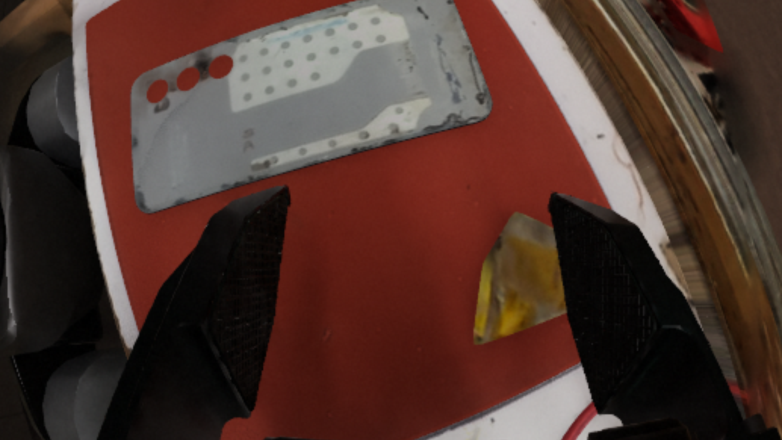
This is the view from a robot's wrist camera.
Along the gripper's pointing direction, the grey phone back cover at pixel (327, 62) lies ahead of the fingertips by 3.7 inches.
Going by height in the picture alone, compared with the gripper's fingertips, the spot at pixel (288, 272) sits lower.
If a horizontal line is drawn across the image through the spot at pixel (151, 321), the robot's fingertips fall above it.
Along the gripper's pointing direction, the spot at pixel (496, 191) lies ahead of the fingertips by 1.9 inches.
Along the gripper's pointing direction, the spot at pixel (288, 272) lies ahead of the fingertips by 1.1 inches.
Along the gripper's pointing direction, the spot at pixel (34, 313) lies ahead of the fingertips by 0.9 inches.
